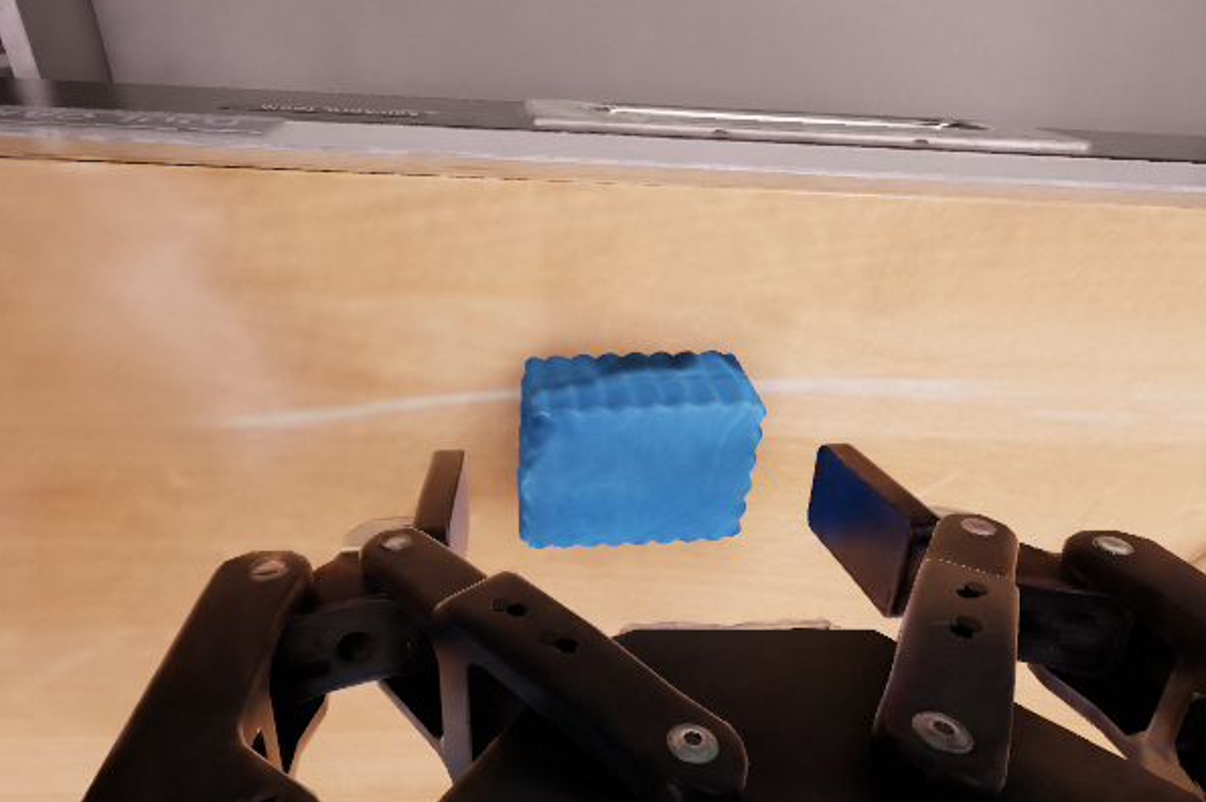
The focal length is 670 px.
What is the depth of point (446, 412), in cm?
19.8
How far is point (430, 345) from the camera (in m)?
0.186
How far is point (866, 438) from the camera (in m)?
0.211
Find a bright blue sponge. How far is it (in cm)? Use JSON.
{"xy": [667, 430], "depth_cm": 17.1}
